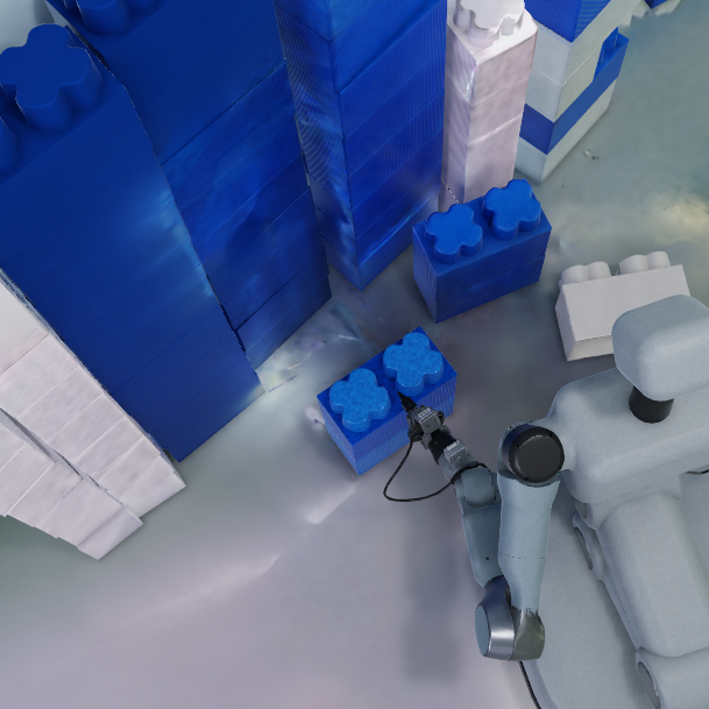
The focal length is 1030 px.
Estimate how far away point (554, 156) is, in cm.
274.7
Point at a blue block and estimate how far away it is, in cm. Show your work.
Pixel: (366, 396)
Opposite edges: (333, 430), (443, 355)
Apparent size = √((443 − 333)² + (430 − 355)²) = 133 px
True size ≈ 31.9 cm
Depth = focal length × true size / apparent size = 1030 × 31.9 / 133 = 247.0 cm
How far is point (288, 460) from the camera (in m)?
2.692
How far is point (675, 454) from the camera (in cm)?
179.1
